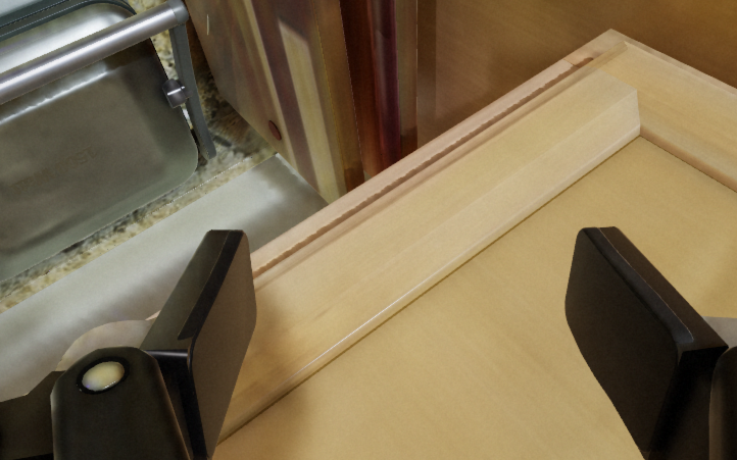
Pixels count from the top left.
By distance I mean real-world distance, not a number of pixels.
So how far is the spot at pixel x=47, y=416 from the spot at pixel x=398, y=34?
Approx. 46.5 centimetres.

So how far is the spot at pixel x=27, y=160 from the spot at pixel x=371, y=440?
Approx. 46.6 centimetres.

So how far is the spot at pixel x=661, y=264 from the spot at pixel x=714, y=112?
Approx. 10.3 centimetres.

Does the spot at pixel x=371, y=440 appear deeper in the image than the spot at pixel x=47, y=416?
Yes.

